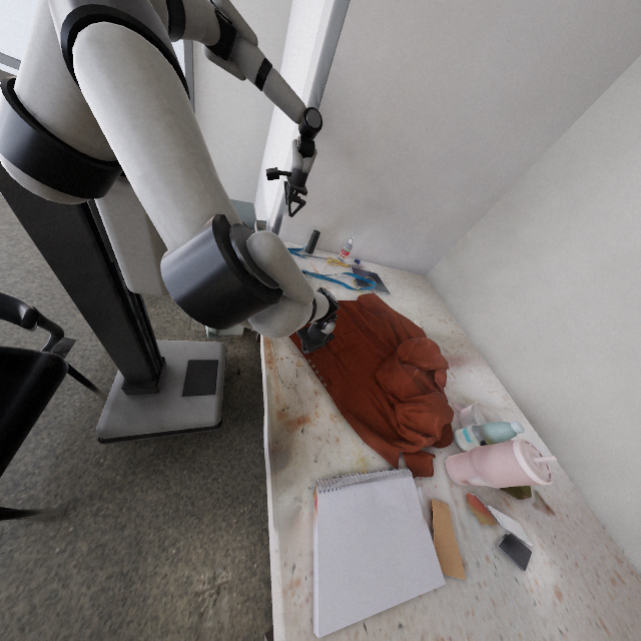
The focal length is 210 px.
The camera sees the surface at (1, 437) at a depth of 575mm.
Looking at the brown jacket at (392, 361) and the pink tumbler at (467, 467), the one further back is the brown jacket.
The z-distance from the camera to the white spiral notebook at (362, 582) is 408mm.
Seen from the camera, the dark flat block at (516, 555) lies at a depth of 564mm.
From the viewpoint of this photo, the chair at (40, 383) is 669mm away.
From where the picture was taken, the surface at (457, 246) is about 1334mm away.
As for the surface at (191, 633) and the surface at (471, 195), the farther away is the surface at (471, 195).
